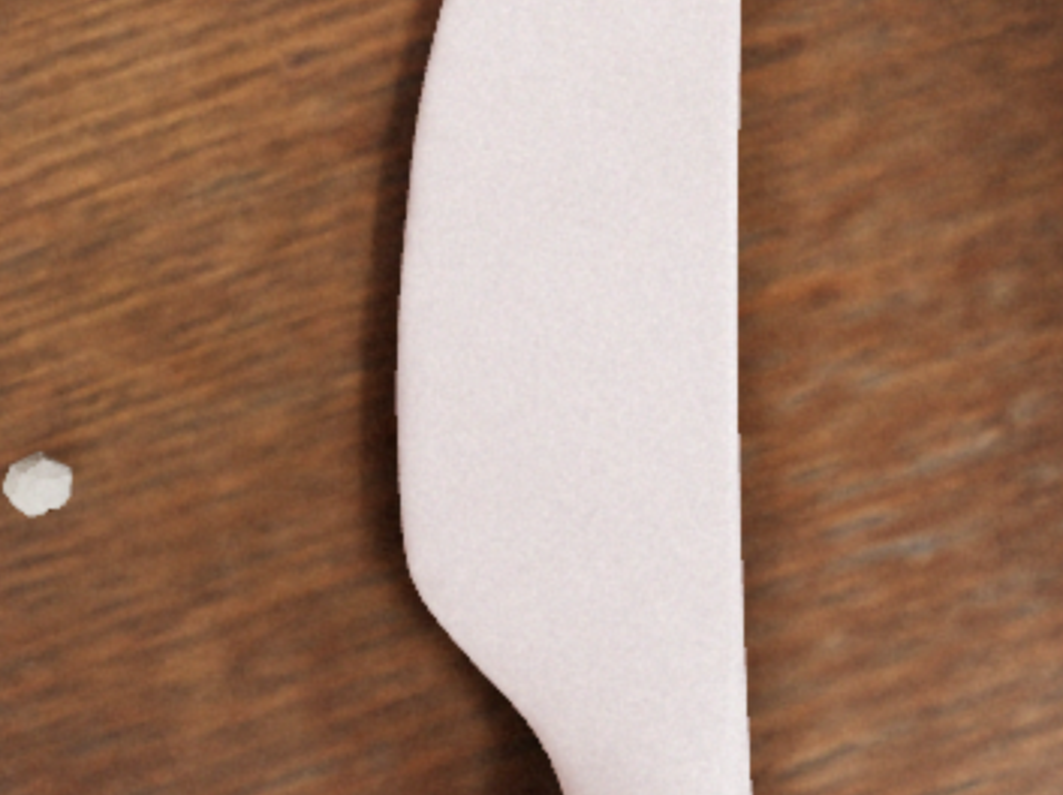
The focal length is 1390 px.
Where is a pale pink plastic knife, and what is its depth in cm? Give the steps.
Location: (576, 278)
Opposite edges: (403, 527), (740, 516)
Span in pixels = sqrt((740 - 403)^2 + (527 - 516)^2) = 337 px
Actual span ≈ 2.2 cm
Distance = focal length * actual span / span in pixels = 1390 * 2.2 / 337 = 9.1 cm
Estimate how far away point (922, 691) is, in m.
0.095
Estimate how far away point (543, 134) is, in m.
0.090
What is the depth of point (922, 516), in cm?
9.5
